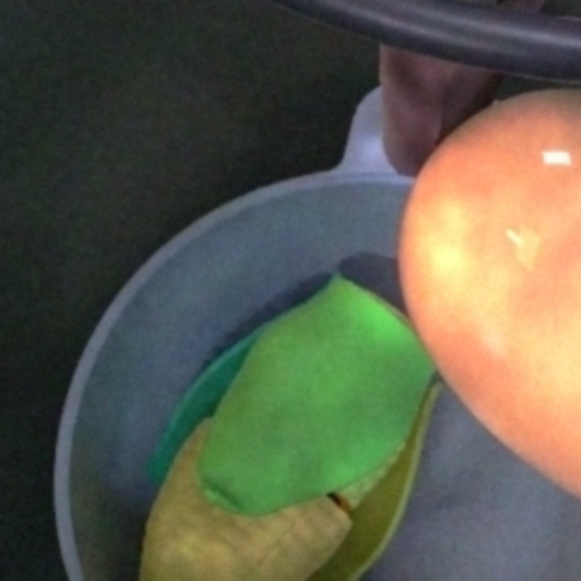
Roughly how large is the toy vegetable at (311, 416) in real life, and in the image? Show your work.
Actual size ≈ 5.2 cm
Edges: (246, 515), (385, 306)
Apparent size = sqrt((385 - 246)^2 + (515 - 306)^2) = 251 px
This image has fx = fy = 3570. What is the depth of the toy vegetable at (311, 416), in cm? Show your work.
Distance = focal length * actual size / apparent size = 3570 * 5.2 / 251 = 74.0 cm
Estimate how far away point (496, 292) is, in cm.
41.6
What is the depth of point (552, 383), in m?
0.415
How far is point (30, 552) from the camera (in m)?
0.743
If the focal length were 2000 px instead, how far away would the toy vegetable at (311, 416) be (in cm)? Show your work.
Distance = focal length * actual size / apparent size = 2000 * 5.2 / 251 = 41.4 cm
